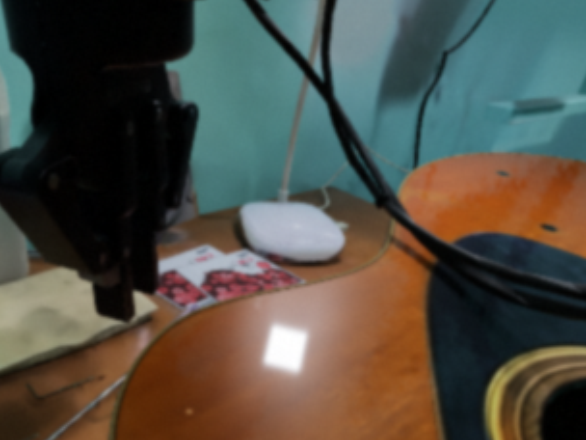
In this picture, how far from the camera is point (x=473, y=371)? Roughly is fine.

16 centimeters

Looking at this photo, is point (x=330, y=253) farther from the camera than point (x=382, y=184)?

yes

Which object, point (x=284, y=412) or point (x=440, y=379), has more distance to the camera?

point (x=440, y=379)

